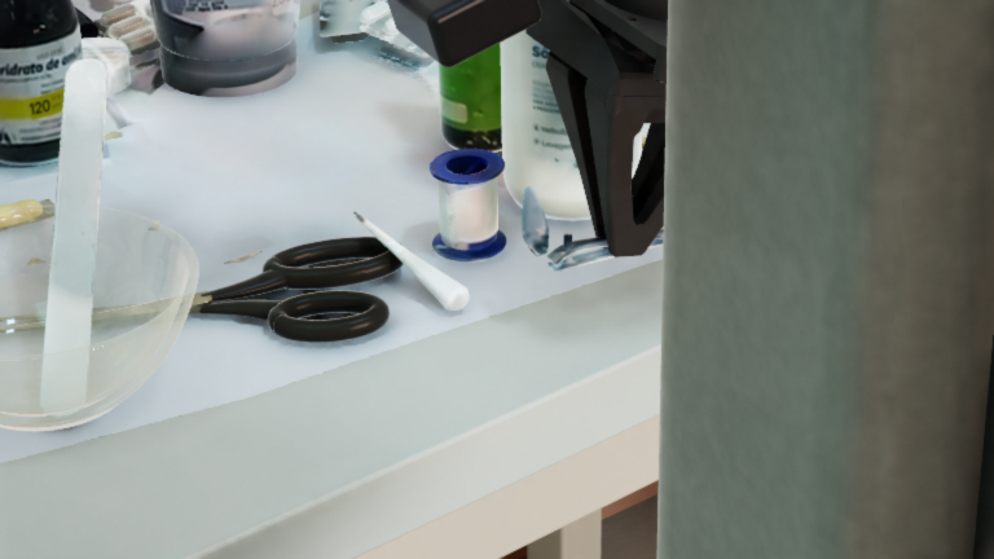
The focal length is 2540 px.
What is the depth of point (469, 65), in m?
1.089
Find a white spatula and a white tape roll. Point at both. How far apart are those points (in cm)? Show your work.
White spatula: pixel (77, 105), depth ≈ 99.6 cm
White tape roll: pixel (457, 197), depth ≈ 101.3 cm
Gap in the image plane ≈ 15.3 cm
Depth gap = 101.3 − 99.6 = 1.7 cm
Total distance = √(gap in the image plane² + depth gap²) = √(15.3² + 1.7²) = 15.4 cm
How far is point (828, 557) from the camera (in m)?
0.508
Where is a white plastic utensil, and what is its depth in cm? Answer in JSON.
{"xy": [451, 295], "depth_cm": 98.0}
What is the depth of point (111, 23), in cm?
120.7
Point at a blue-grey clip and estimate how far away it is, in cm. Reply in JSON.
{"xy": [561, 254], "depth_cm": 96.5}
